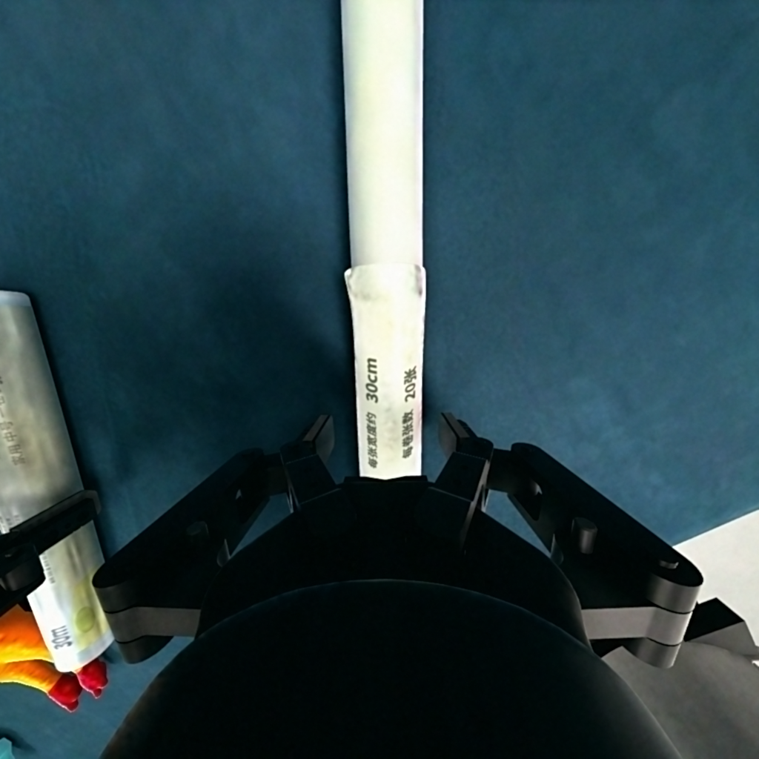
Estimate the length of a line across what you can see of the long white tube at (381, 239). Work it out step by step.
True size ≈ 3.8 cm
Edge pixels: (350, 239), (422, 239)
Size in pixels = 422 - 350 = 72 px
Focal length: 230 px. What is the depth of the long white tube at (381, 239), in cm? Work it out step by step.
Distance = focal length · true size / size in pixels = 230 · 3.8 / 72 = 12.1 cm
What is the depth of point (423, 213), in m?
0.142
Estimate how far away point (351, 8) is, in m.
0.098
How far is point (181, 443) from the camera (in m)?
0.183
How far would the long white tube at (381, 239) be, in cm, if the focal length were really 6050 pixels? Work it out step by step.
Distance = focal length · true size / size in pixels = 6050 · 3.8 / 72 = 319.3 cm
